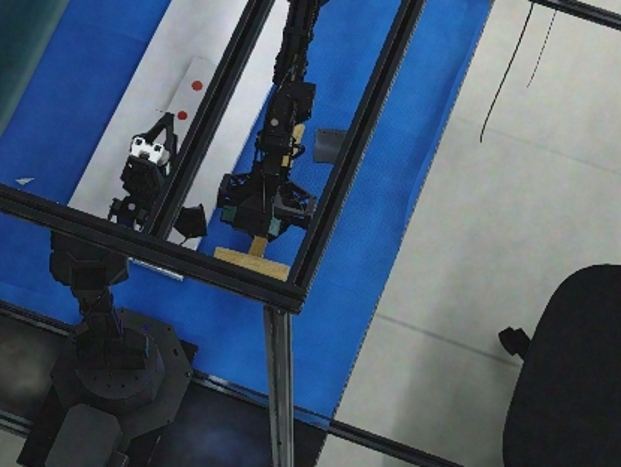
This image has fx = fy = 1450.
Does the camera see pixel (108, 362) at a greater distance than pixel (96, 95)?
No
How far off is pixel (232, 211) from whoever took this picture? I need it in metres. A rough figure will do.
2.1 m.
Could you estimate how far pixel (48, 312) is from the camera? I need it in metres. A rough figure will do.
Looks like 2.3 m.
camera to pixel (192, 407) distance pls
I need it in metres. A rough figure will do.
It's 2.2 m away.
